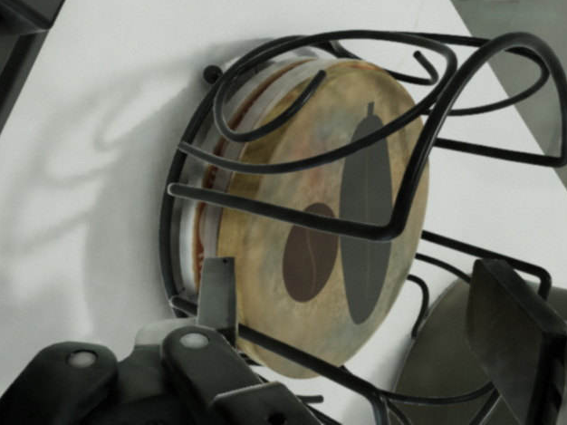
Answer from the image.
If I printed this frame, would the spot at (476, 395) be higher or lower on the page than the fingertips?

lower

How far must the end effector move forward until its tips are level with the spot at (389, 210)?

62 millimetres

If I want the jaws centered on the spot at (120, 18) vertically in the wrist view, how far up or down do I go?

62 millimetres up

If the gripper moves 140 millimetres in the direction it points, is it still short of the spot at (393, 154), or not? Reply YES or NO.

NO

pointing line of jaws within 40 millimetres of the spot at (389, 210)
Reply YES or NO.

YES

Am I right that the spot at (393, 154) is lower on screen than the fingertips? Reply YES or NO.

NO

